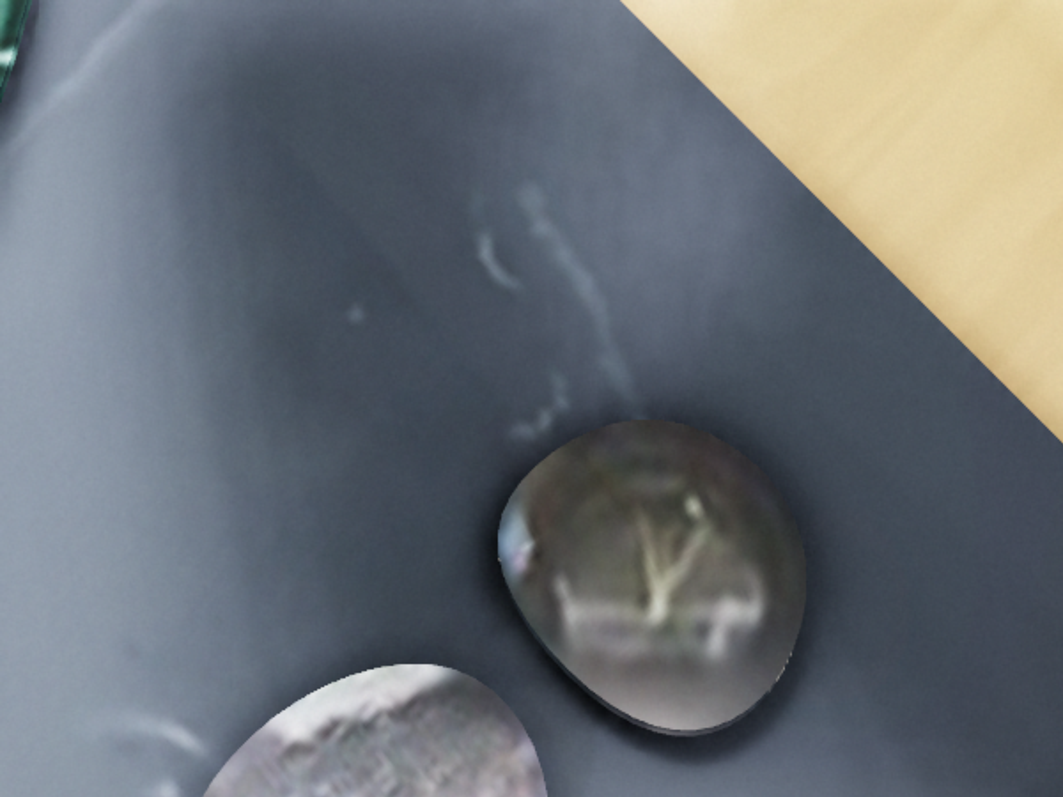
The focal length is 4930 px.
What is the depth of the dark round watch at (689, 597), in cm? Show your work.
Physical size ≈ 3.5 cm
Edge pixels: (547, 455), (775, 683)
Apparent size = √((775 − 547)² + (683 − 455)²) = 322 px
Distance = focal length × physical size ÷ apparent size = 4930 × 3.5 ÷ 322 = 53.6 cm
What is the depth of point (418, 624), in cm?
54.2
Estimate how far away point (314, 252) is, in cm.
54.8
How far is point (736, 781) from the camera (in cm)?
54.0
